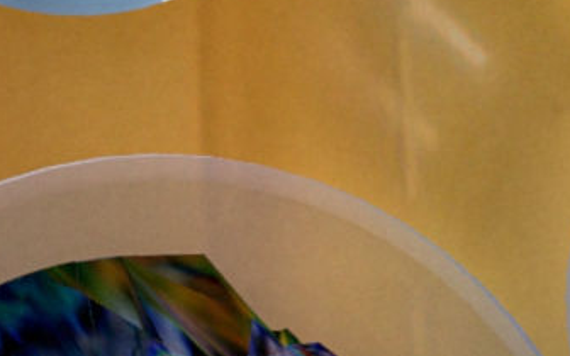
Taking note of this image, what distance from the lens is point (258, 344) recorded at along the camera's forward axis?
0.195m

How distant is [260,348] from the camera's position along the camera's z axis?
0.195m

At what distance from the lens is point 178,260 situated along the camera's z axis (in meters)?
0.183

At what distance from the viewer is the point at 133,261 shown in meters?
0.181

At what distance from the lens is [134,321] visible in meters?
0.187

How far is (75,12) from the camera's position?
0.209 m
